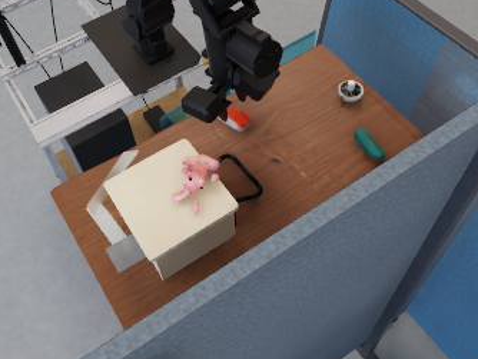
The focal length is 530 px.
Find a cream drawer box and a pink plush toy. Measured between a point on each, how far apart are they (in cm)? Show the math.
Cream drawer box: at (136, 196), depth: about 78.8 cm
Pink plush toy: at (202, 163), depth: about 78.1 cm
Offset in the image plane: about 10.9 cm
Depth offset = 78.8 - 78.1 = 0.7 cm
Total distance = sqrt(offset in the image plane^2 + depth offset^2) = sqrt(10.9^2 + 0.7^2) = 10.9 cm
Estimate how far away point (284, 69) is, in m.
1.05
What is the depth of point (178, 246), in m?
0.74
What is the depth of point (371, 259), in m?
0.74
